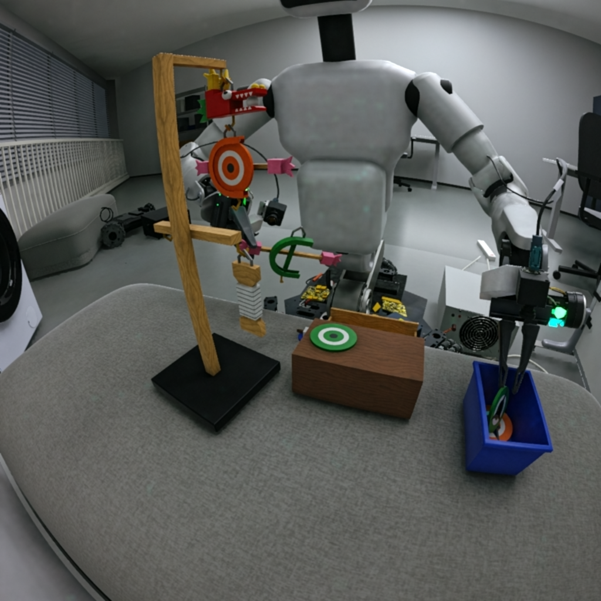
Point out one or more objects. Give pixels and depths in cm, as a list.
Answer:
- stand [237,370]: 37.5 cm
- reel [248,310]: 30.4 cm
- chest [332,378]: 32.8 cm
- green disc [323,339]: 35.2 cm

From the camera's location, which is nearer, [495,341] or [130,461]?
[130,461]

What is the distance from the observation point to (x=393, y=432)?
306 millimetres

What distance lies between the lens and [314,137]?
0.505 m

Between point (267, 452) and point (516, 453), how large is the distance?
255 mm

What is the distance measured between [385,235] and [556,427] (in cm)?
182.4

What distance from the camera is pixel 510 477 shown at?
235 mm

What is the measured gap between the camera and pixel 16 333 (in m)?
0.859

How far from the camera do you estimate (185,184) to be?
1.610ft

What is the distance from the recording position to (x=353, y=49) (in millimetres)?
410

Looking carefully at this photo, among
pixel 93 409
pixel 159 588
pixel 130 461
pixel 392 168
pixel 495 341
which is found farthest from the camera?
pixel 495 341

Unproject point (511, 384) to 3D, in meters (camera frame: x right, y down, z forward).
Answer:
(0.260, 0.104, 0.301)

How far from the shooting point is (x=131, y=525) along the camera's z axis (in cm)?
21.6

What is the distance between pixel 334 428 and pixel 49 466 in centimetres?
38.1

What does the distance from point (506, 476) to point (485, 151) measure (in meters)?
0.466

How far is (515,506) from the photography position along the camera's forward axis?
0.205 meters

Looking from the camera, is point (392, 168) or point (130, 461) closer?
point (130, 461)

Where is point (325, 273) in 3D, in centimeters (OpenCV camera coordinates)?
(9.9, -10.8, 119.5)
